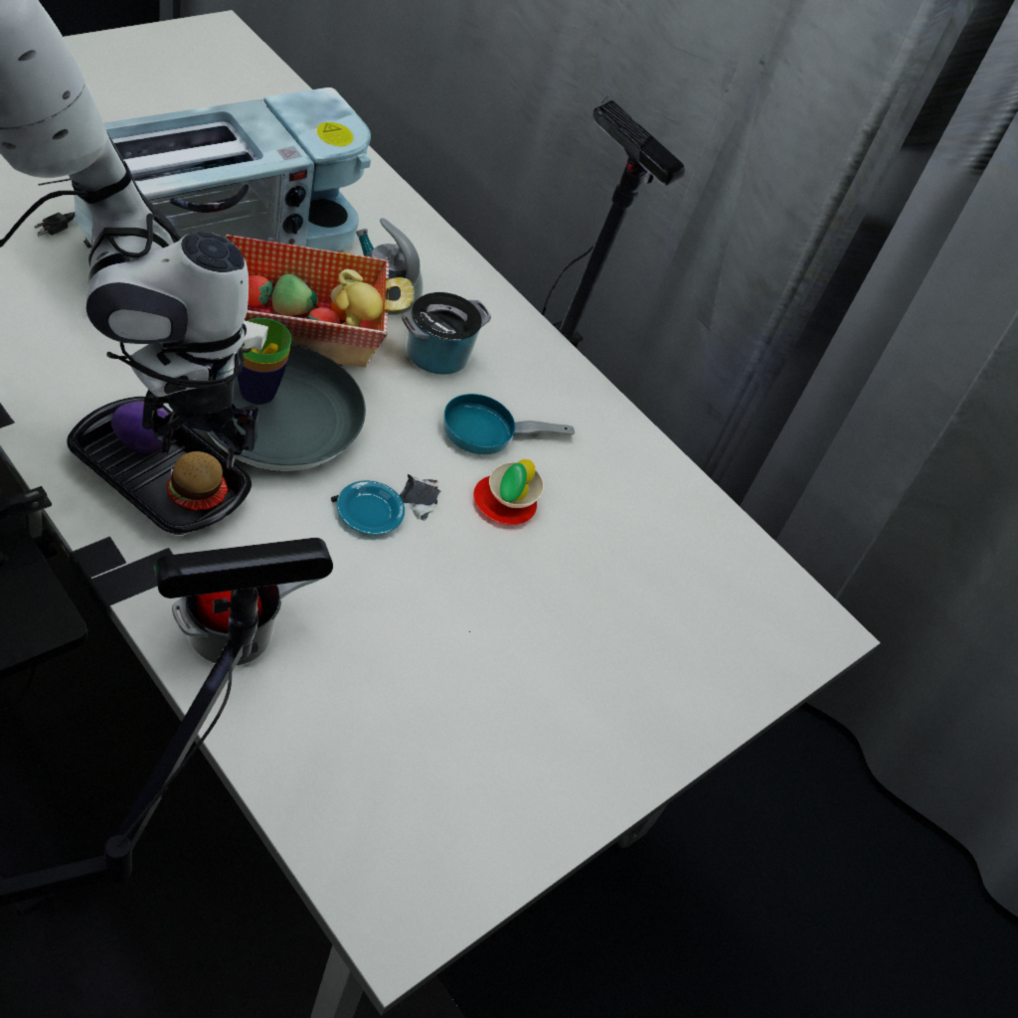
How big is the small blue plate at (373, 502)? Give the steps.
Actual span ≈ 9.7 cm
Edge pixels: (337, 507), (404, 507)
Apparent span = 404 - 337 = 67 px
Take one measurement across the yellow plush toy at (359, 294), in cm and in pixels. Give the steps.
Actual span ≈ 6.1 cm
Edge pixels: (339, 308), (372, 286)
Apparent span = √((372 - 339)² + (308 - 286)²) = 40 px
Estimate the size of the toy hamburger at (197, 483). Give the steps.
Actual span ≈ 8.1 cm
Edge pixels: (197, 451), (197, 510)
Apparent span = 510 - 451 = 59 px
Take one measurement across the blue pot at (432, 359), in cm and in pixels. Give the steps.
Actual span ≈ 10.7 cm
Edge pixels: (406, 337), (471, 355)
Apparent span = √((471 - 406)² + (355 - 337)²) = 67 px
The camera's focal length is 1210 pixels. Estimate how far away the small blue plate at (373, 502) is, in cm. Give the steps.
Depth = focal length × actual span / apparent span = 1210 × 9.7 / 67 = 175.2 cm
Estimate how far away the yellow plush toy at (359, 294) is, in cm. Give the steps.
Depth = focal length × actual span / apparent span = 1210 × 6.1 / 40 = 184.5 cm
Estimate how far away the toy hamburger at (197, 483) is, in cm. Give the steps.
Depth = focal length × actual span / apparent span = 1210 × 8.1 / 59 = 166.1 cm
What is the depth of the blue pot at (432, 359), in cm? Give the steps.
Depth = focal length × actual span / apparent span = 1210 × 10.7 / 67 = 193.2 cm
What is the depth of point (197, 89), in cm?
231.1
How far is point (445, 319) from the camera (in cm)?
190.2
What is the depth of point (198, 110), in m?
1.915
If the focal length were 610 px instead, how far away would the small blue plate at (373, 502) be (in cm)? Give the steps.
Depth = focal length × actual span / apparent span = 610 × 9.7 / 67 = 88.3 cm
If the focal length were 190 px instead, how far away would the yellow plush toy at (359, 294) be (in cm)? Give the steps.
Depth = focal length × actual span / apparent span = 190 × 6.1 / 40 = 29.0 cm
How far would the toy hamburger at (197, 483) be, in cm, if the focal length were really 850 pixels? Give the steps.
Depth = focal length × actual span / apparent span = 850 × 8.1 / 59 = 116.7 cm
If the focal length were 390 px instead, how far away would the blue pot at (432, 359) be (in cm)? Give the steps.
Depth = focal length × actual span / apparent span = 390 × 10.7 / 67 = 62.3 cm
